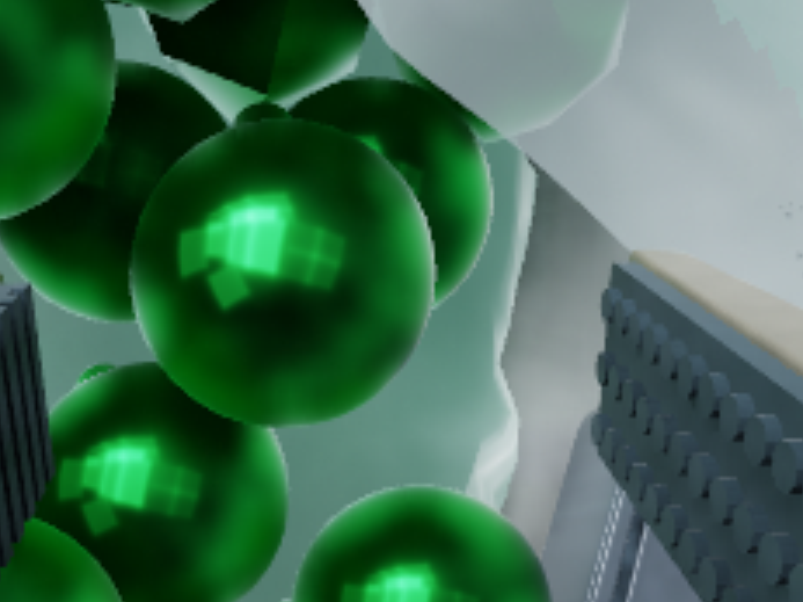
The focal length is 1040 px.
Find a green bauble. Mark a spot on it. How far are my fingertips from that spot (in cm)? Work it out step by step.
Where the fingertips would meet: pixel (317, 358), depth: about 10.2 cm
Green bauble: pixel (255, 314), depth: about 11.4 cm
Ahead = object depth - fingertip depth = 11.4 - 10.2 = 1.2 cm
Right of the fingertips: about -0.6 cm
Down from the fingertips: about -0.6 cm
Distance = sqrt(ahead^2 + right^2 + down^2) = sqrt(1.2^2 + (-0.6)^2 + (-0.6)^2) = 1.5 cm
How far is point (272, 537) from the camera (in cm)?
14.2
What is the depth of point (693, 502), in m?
0.077
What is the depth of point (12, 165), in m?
0.114
